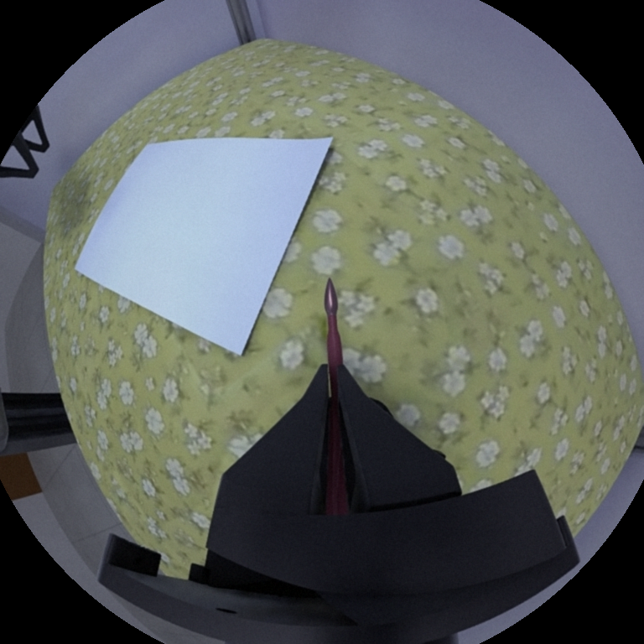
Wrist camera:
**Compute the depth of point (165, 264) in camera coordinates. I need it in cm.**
I'd say 19.0 centimetres.

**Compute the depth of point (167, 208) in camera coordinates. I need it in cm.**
I'd say 20.3 centimetres.

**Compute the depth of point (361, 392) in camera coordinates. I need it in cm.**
I'd say 7.9 centimetres.

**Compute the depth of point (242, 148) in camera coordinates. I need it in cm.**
I'd say 20.8 centimetres.

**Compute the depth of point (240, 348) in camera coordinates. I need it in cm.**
I'd say 16.8 centimetres.

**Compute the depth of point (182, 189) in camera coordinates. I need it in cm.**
I'd say 20.6 centimetres.

